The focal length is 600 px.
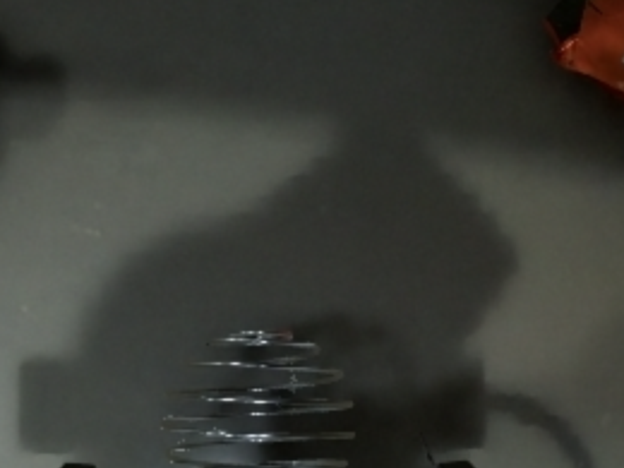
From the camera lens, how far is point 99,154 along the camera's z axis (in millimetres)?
200

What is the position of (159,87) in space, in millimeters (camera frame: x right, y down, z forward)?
(-55, -53, 208)

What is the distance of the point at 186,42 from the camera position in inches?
8.43

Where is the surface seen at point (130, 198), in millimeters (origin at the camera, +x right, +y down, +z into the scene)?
(-62, -12, 198)

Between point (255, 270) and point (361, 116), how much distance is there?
6.8cm

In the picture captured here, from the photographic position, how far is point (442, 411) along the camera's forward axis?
0.19 metres

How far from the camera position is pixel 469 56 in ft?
0.74

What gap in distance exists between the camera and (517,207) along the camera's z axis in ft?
0.70

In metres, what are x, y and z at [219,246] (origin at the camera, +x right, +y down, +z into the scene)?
(-0.031, 0.004, 0.198)

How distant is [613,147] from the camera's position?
0.23 meters

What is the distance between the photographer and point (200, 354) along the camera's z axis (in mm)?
189

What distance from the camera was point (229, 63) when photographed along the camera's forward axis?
0.21 meters

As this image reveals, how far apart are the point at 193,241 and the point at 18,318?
0.07m

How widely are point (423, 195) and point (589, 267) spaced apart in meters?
0.07

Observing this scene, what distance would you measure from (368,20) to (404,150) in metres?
0.06

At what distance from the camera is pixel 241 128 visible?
8.20 inches
